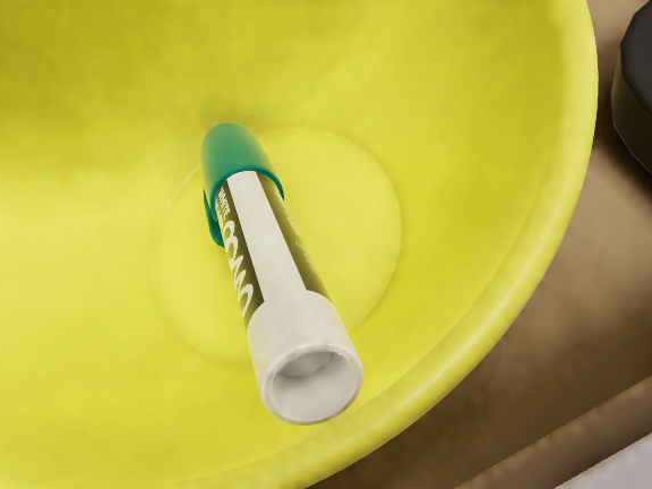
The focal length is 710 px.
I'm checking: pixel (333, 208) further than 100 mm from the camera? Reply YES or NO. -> YES
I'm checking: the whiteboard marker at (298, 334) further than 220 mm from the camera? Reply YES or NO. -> NO
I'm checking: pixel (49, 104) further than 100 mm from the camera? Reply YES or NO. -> YES
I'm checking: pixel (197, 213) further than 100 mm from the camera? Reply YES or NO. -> YES
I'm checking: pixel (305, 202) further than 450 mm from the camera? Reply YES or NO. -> NO
